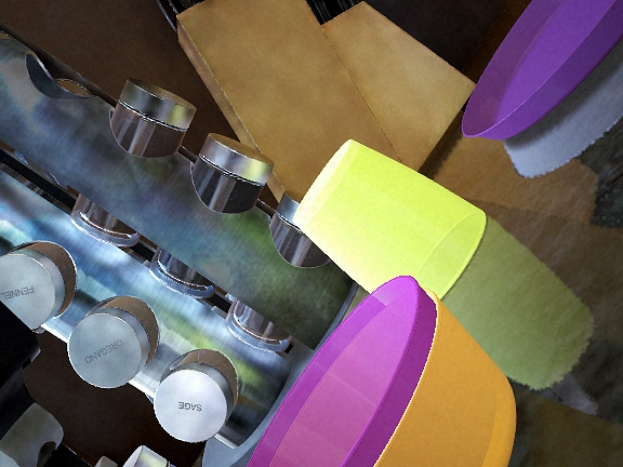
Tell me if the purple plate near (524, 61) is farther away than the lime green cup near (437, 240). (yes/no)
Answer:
yes
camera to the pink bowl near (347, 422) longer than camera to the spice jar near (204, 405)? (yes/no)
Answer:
no
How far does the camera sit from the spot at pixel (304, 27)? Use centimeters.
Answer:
around 66.7 cm
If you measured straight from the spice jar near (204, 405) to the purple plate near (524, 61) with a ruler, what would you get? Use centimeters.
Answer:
around 31.6 cm
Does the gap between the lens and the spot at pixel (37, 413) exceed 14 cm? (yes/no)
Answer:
yes
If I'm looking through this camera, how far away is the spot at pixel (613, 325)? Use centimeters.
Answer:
around 29.4 cm
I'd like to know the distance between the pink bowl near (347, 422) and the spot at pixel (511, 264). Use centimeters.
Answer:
around 10.5 cm
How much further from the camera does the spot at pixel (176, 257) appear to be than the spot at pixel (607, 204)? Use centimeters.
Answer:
around 15.9 cm
